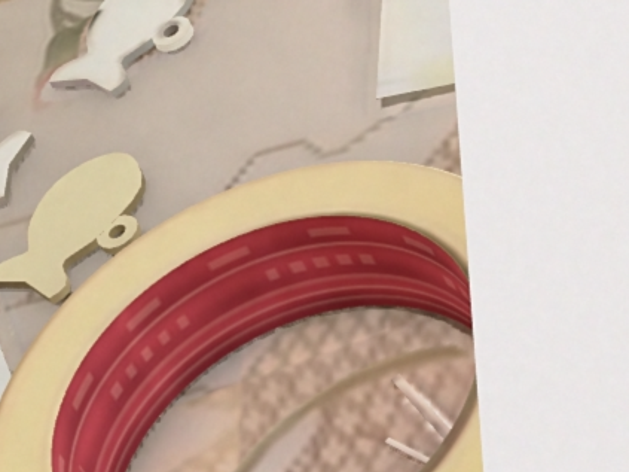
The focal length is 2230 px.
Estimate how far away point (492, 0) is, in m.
0.18
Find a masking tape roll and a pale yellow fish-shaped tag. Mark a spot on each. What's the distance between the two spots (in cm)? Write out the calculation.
Masking tape roll: at (127, 340), depth ≈ 41.4 cm
Pale yellow fish-shaped tag: at (109, 179), depth ≈ 47.5 cm
Gap in the image plane ≈ 3.9 cm
Depth gap = 47.5 − 41.4 = 6.1 cm
Distance = √(gap in the image plane² + depth gap²) = √(3.9² + 6.1²) = 7.2 cm
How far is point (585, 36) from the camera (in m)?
0.18
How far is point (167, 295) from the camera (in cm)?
41.5
